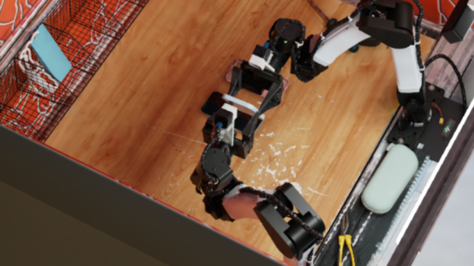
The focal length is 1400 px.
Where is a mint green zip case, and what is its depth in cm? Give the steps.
Position in the image: (388, 192)
Opposite edges: (375, 171), (404, 187)
Apparent span = √((404 − 375)² + (187 − 171)²) = 33 px
Actual span ≈ 7.7 cm
Distance from the camera = focal length × actual span / apparent span = 1400 × 7.7 / 33 = 326.7 cm
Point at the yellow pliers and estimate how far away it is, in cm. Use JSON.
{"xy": [342, 226], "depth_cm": 322.7}
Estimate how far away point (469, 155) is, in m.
2.274
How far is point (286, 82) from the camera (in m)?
3.458
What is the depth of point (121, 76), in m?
3.462
